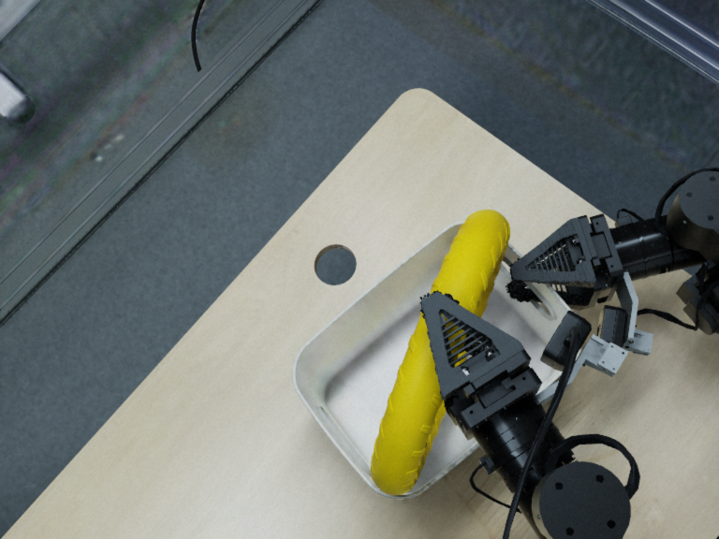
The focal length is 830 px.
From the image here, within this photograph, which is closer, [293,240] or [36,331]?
[293,240]

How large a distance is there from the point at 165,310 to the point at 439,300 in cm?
113.1

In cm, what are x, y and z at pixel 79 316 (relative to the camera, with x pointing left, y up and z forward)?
(56.6, -9.6, 168.0)

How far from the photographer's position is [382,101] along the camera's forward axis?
1.74 metres

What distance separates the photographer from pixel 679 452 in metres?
0.90

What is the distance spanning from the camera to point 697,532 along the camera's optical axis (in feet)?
2.88

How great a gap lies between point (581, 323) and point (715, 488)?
375mm

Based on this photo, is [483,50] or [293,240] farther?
[483,50]

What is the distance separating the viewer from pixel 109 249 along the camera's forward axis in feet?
5.63

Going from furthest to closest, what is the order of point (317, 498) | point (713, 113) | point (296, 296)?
point (713, 113)
point (296, 296)
point (317, 498)

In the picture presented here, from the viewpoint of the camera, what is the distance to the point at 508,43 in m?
1.75

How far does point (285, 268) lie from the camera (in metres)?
1.02

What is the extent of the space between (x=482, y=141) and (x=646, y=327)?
0.978 feet

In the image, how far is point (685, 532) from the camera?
2.884 feet

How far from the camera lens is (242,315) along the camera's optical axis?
1004 mm

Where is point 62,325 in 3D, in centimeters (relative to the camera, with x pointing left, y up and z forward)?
(60.0, -11.2, 167.8)

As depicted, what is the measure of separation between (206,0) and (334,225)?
105.2 centimetres

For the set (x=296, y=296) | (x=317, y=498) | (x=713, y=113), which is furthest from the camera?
(x=713, y=113)

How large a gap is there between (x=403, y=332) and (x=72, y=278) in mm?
975

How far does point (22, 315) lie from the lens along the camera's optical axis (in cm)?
169.4

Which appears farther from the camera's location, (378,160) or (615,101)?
(615,101)

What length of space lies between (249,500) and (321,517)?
0.279ft

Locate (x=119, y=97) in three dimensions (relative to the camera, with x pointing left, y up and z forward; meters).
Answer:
(0.525, 0.376, 1.817)
